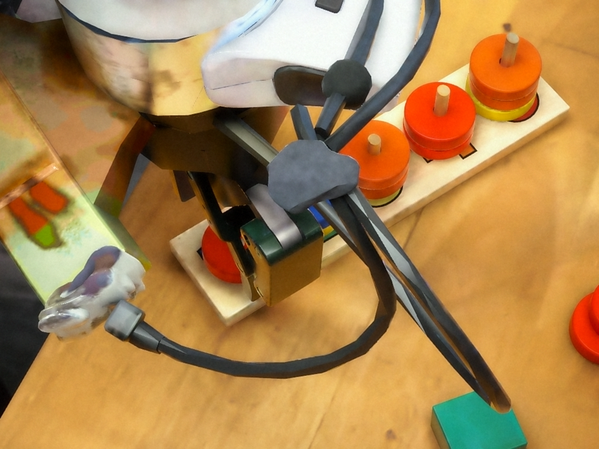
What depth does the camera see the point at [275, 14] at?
0.46 metres or so.

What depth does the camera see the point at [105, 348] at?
0.66 metres or so.

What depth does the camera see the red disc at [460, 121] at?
0.68 metres or so.

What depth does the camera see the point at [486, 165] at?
0.70 metres or so.

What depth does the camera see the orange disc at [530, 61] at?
0.69 metres or so.

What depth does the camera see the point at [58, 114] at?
0.48 metres or so.

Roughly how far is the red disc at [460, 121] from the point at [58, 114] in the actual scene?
My estimate is 0.26 metres.

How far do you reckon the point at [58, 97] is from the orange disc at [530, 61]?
About 0.29 metres apart.

